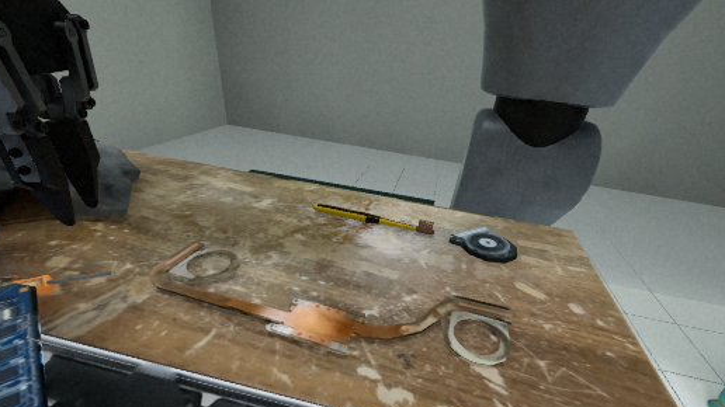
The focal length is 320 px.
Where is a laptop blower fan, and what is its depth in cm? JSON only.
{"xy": [486, 242], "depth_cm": 32.7}
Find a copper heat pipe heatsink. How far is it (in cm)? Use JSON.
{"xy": [346, 323], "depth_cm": 22.1}
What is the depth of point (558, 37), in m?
0.362
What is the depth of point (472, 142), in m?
0.458
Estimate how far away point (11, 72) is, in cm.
15.7
